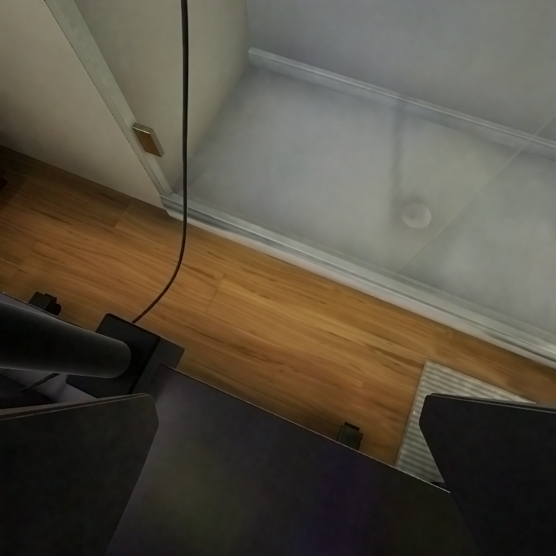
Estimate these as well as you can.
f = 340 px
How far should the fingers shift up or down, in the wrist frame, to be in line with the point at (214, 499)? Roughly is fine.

23 cm down

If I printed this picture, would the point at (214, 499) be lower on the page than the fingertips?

yes

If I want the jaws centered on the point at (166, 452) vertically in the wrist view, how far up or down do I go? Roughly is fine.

20 cm down

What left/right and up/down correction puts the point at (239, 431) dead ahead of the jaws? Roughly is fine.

4 cm to the left, then 19 cm down

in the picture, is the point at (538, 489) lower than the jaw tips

yes

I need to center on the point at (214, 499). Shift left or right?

left

